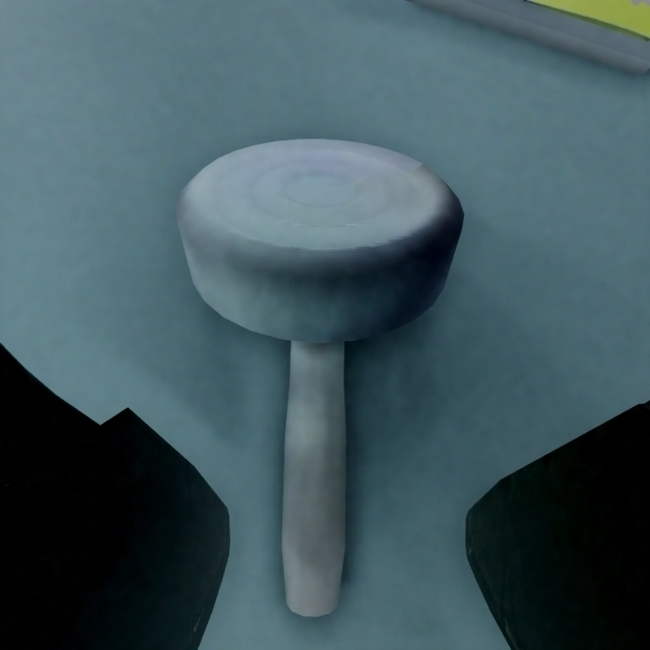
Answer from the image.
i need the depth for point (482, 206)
6.0 inches

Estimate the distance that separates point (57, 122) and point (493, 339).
7.6 inches

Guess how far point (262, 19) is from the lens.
7.2 inches

